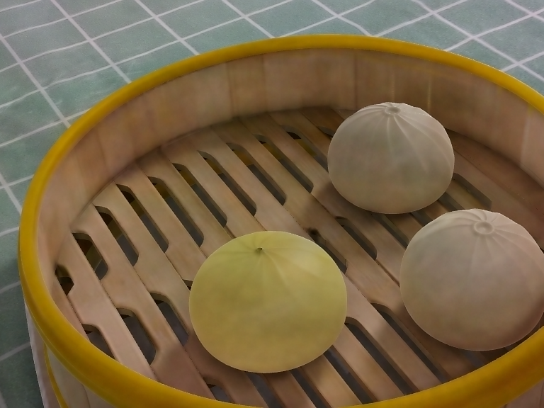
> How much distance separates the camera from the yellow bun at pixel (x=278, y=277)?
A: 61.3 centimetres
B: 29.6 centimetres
B
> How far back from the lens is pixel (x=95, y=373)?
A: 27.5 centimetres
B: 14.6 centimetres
A
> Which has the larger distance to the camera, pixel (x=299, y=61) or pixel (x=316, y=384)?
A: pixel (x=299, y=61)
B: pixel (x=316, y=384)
A
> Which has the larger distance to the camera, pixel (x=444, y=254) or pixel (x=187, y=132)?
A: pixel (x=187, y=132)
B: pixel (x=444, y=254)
A
